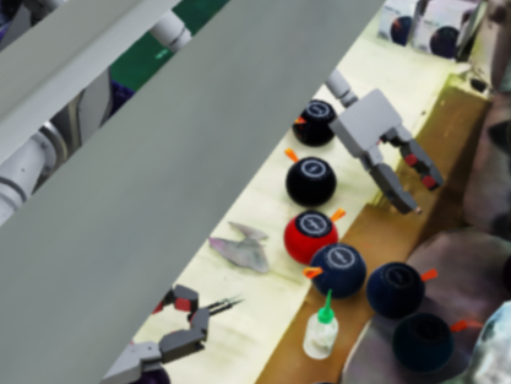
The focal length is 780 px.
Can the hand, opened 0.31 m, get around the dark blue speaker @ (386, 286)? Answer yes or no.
yes
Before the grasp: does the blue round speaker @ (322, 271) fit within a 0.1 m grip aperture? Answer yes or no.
no
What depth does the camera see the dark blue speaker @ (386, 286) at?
I'd say 1.7 m.
